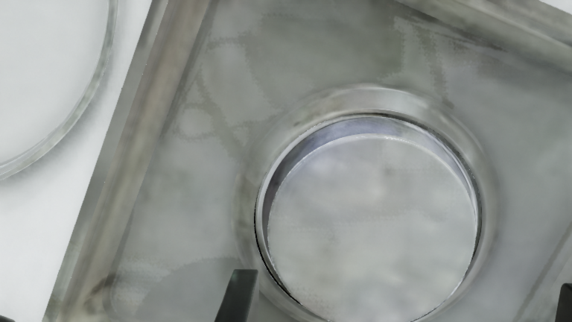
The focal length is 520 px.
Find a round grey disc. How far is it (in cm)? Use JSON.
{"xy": [352, 257], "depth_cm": 20.4}
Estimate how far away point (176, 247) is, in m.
0.244
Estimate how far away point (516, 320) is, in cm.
24.6
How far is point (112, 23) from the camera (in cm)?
18.7
